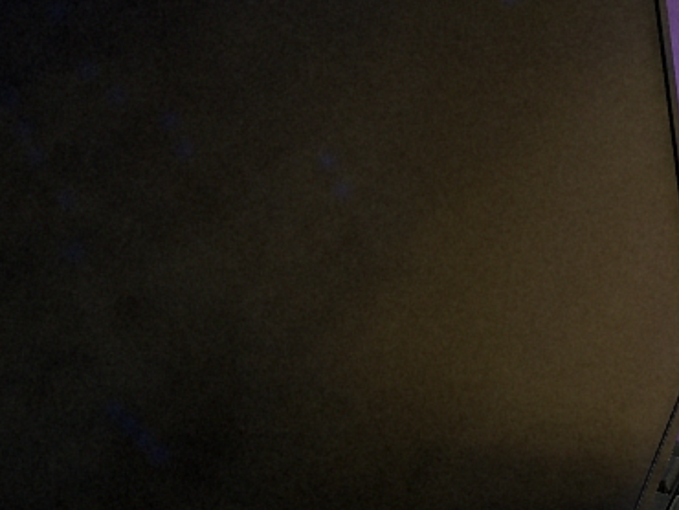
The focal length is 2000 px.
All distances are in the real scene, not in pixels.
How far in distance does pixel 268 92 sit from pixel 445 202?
0.086 m

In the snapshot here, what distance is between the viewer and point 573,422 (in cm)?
51.0

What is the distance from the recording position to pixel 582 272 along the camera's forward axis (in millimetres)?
500

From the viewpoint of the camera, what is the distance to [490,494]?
1.514 ft

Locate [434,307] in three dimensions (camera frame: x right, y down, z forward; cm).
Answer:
(2.0, 1.1, 41.4)

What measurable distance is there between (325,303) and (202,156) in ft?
0.191

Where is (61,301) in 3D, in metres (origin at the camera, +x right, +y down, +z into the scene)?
(-0.040, 0.007, 0.286)

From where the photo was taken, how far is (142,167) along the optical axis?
30.1cm

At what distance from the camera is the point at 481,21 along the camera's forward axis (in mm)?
416

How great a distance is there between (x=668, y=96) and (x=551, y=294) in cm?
9.1

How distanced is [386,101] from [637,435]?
0.216 meters

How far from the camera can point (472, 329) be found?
436 mm

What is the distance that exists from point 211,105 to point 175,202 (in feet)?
0.058

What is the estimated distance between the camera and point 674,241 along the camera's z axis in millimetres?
571

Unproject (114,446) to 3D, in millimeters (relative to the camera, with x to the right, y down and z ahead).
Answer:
(-34, 29, 305)

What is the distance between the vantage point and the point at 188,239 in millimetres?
317

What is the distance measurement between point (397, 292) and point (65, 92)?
5.14 inches

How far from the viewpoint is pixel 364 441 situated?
0.391 m
